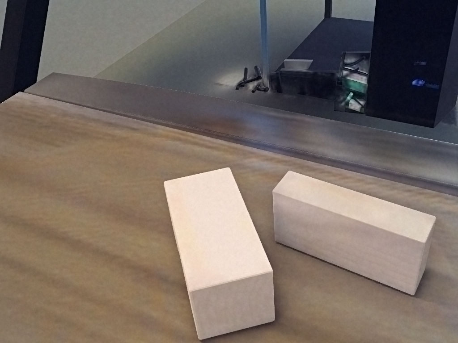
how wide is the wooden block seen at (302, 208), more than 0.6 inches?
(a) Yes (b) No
(a) Yes
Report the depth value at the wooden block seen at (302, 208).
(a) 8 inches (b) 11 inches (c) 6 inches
(a) 8 inches
